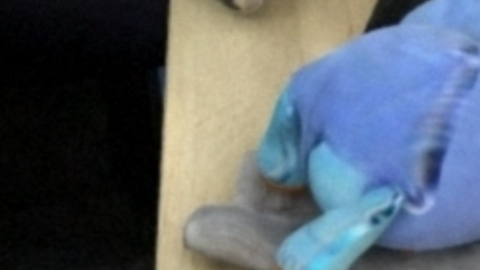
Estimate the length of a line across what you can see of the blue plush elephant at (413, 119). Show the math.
Physical span ≈ 13.2 cm
Endpoints: (370, 33), (474, 242)
Span in the image = √((474 - 370)² + (242 - 33)²) = 233 px
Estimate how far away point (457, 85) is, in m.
0.565
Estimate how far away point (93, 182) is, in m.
2.263
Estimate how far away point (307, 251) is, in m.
0.595
